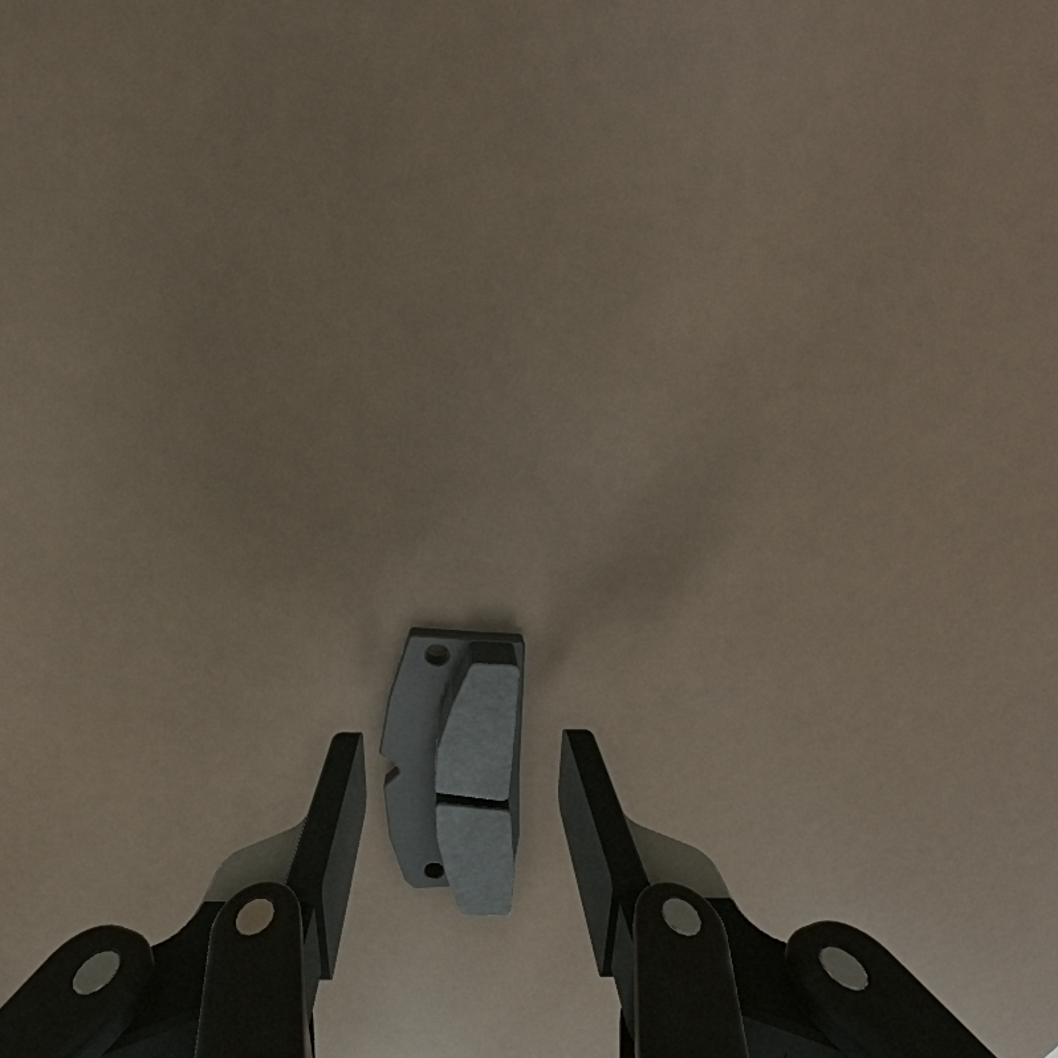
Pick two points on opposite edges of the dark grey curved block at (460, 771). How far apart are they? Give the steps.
Physical size ≈ 3.8 cm
Edge pixels: (391, 769), (519, 773)
Size in the image = √((519 - 391)² + (773 - 769)²) = 128 px
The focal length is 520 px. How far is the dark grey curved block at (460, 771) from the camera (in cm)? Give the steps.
Depth = focal length × physical size / size in the image = 520 × 3.8 / 128 = 15.4 cm
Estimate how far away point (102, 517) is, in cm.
13.4
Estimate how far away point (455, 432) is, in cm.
12.8
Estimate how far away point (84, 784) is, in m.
0.159
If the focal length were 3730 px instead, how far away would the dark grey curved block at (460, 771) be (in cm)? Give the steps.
Depth = focal length × physical size / size in the image = 3730 × 3.8 / 128 = 110.7 cm
